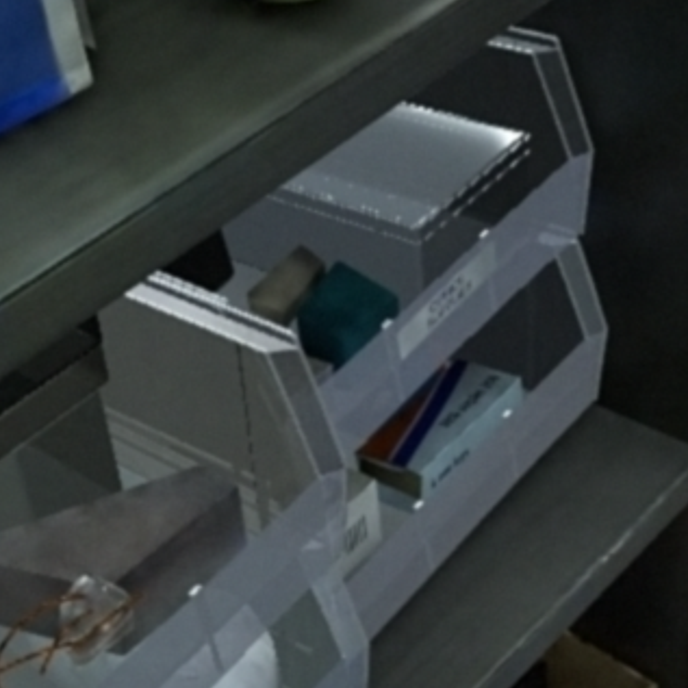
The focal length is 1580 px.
| pixel <600, 413> range from camera | 99 centimeters. |
| measured depth of pixel <113, 14> | 62 centimeters. |
| depth to pixel <324, 113> | 56 centimeters. |
| distance from camera to pixel <641, 419> | 98 centimeters. |
| proximity winner pixel <602, 35> vs pixel <66, 103> | Pixel <66, 103>. |
| measured depth of pixel <222, 146> | 53 centimeters. |
| distance from pixel <641, 419> to pixel <602, 35> | 25 centimeters. |
